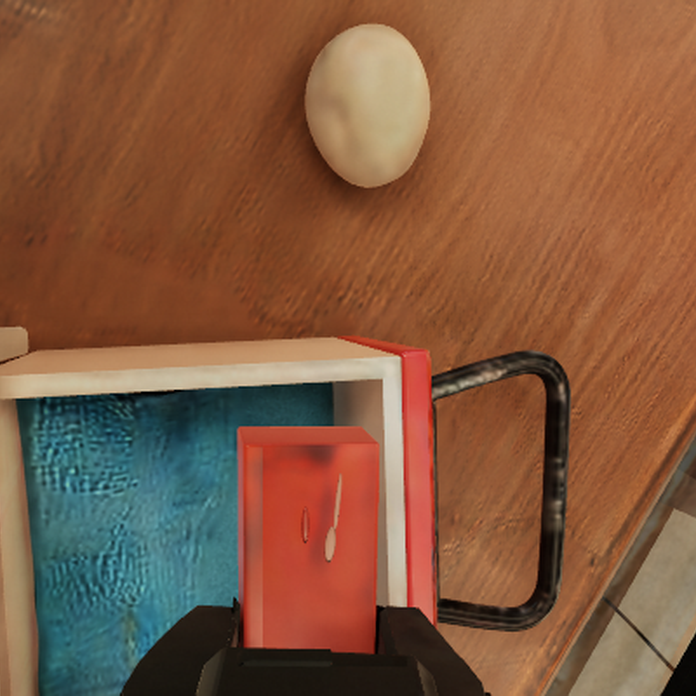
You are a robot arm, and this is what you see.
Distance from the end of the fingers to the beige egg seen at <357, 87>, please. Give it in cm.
~17.4 cm
